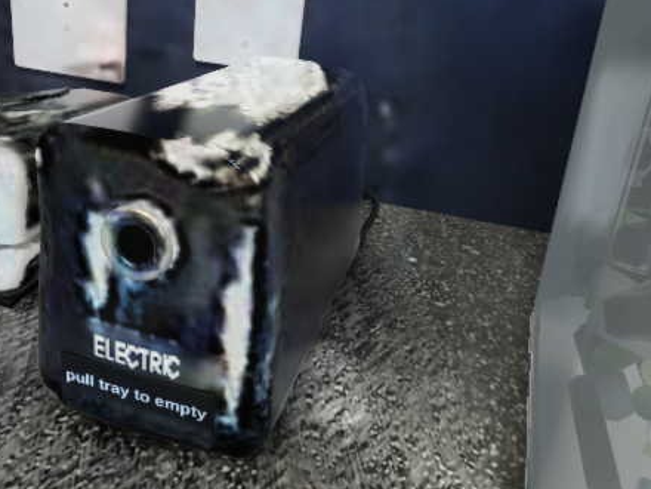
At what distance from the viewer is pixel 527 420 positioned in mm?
237

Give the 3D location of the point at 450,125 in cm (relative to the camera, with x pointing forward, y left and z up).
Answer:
(40.3, -7.9, 7.6)

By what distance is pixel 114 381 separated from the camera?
0.189 m

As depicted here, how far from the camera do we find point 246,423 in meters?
0.187

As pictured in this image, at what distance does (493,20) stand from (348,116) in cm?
16.6

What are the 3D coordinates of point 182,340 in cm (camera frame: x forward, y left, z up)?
(17.8, 4.1, -2.8)

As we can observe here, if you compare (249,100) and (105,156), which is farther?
(249,100)

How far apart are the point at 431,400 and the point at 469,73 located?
0.225 metres

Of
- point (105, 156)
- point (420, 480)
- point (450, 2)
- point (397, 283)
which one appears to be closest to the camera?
point (105, 156)

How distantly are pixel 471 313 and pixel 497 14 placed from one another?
183mm

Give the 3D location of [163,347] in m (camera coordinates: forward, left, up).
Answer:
(0.180, 0.048, -0.030)

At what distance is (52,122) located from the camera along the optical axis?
27.3 cm

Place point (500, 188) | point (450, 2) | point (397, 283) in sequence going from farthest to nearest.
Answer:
point (500, 188), point (450, 2), point (397, 283)

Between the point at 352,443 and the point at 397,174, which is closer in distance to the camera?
the point at 352,443

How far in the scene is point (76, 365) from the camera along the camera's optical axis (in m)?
0.190

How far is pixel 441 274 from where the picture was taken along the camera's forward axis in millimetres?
343

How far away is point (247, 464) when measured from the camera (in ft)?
0.651

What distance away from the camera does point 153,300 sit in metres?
0.174

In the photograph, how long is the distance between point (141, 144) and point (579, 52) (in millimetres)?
305

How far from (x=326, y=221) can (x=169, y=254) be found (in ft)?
0.275

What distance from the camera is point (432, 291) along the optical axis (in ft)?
1.063

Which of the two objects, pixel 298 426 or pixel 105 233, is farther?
pixel 298 426

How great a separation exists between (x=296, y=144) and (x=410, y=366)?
11.5 cm
